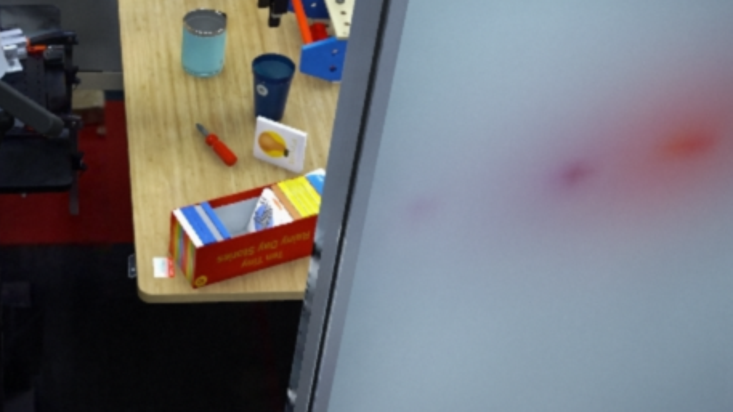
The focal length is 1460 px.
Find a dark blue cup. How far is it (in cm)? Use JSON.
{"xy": [263, 66], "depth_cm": 288.2}
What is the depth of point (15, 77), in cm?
287.1
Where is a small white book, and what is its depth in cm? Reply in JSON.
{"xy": [287, 146], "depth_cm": 276.0}
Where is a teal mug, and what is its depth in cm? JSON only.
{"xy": [204, 28], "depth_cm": 300.5}
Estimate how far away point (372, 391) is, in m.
1.966
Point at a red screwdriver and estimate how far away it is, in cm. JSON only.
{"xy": [228, 157], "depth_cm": 276.7}
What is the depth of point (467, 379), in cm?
201.0
